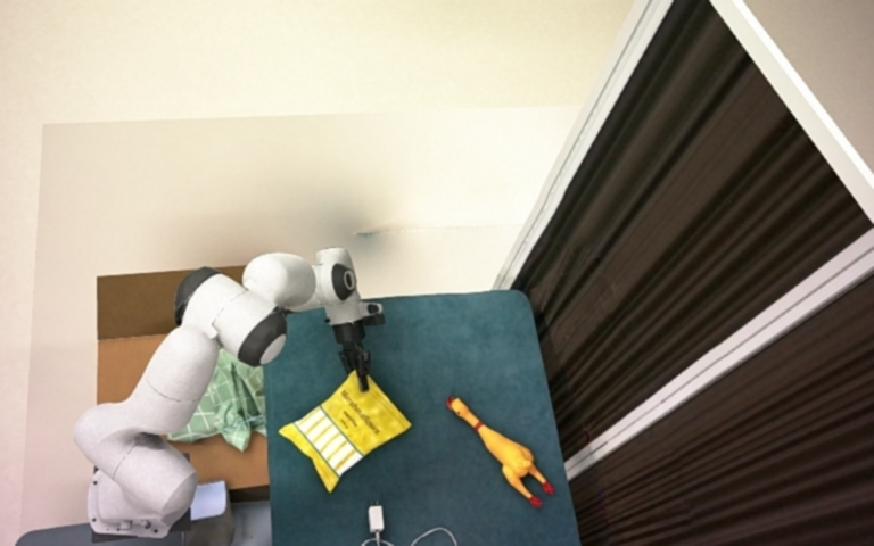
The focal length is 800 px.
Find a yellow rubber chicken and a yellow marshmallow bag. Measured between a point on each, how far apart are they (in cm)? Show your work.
Yellow rubber chicken: pixel (516, 462), depth ≈ 191.0 cm
Yellow marshmallow bag: pixel (332, 425), depth ≈ 185.0 cm
Difference across the image ≈ 44.0 cm
Depth difference = 191.0 - 185.0 = 6.0 cm
Total distance = √(difference across the image² + depth difference²) = √(44.0² + 6.0²) = 44.4 cm
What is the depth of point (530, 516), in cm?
190.8
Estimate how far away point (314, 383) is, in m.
1.972
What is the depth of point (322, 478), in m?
1.845
